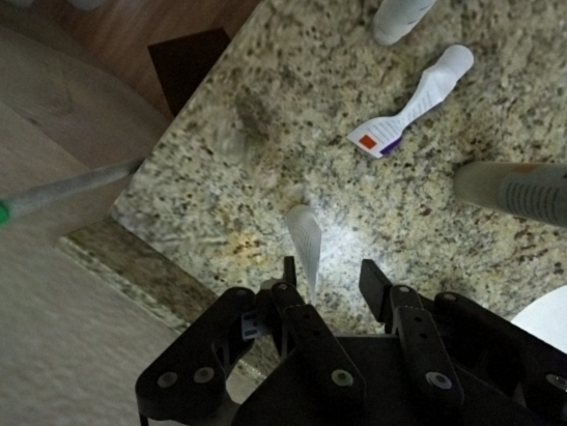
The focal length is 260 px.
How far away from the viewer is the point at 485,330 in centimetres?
9.6

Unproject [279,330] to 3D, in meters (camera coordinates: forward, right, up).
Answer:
(0.118, -0.002, -0.055)

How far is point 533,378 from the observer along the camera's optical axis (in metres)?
0.073

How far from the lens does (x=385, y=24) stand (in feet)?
0.835

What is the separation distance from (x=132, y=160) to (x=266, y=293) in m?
0.295

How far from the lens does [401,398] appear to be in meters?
0.068

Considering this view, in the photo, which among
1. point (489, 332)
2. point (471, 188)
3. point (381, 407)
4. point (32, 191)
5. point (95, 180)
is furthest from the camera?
point (471, 188)

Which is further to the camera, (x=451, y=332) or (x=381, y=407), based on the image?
(x=451, y=332)

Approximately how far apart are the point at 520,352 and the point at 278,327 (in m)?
0.089

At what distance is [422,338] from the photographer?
0.082 m

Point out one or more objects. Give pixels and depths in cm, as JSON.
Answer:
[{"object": "green handled stick", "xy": [13, 205], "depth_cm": 19.4}, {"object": "spray can", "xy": [480, 182], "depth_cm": 27.7}, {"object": "small white tube", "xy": [457, 63], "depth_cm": 26.4}]

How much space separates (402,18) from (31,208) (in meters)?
0.343

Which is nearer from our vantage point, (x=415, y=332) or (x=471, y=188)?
(x=415, y=332)

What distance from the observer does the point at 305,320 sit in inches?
3.48

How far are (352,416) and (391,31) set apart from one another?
0.308 meters

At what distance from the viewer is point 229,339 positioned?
4.57 inches

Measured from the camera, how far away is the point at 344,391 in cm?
6.2

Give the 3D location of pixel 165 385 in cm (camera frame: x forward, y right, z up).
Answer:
(6.7, -3.2, -4.6)
